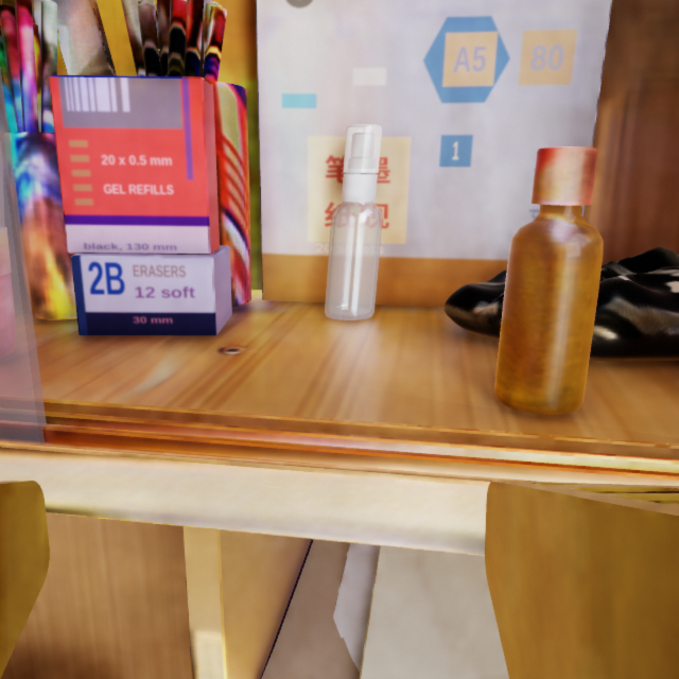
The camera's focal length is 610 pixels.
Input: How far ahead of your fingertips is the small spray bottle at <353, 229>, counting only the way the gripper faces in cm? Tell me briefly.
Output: Something like 25.6 cm.
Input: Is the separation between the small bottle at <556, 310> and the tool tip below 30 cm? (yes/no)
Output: yes
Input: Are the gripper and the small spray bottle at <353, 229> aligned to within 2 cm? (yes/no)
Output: no
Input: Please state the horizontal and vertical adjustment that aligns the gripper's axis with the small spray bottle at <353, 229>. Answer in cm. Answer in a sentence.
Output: To center the small spray bottle at <353, 229> on the tool axis, the gripper moves 1.8 cm to the right and 3.5 cm up.
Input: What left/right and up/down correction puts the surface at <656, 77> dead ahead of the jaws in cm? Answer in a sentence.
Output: Jog 20.4 cm to the right and 12.4 cm up.
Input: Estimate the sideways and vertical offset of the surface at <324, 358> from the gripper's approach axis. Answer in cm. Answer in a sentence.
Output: The sideways and vertical offset from the gripper's axis to the surface at <324, 358> is 0.3 cm to the right and 2.3 cm down.
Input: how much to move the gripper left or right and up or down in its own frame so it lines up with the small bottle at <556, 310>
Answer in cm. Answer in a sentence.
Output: The sideways and vertical offset from the gripper's axis to the small bottle at <556, 310> is 8.4 cm to the right and 1.1 cm up.
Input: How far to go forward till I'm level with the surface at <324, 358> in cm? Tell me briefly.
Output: About 19.2 cm.
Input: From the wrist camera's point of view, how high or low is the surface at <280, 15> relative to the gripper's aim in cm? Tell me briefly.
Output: 15.5 cm up.
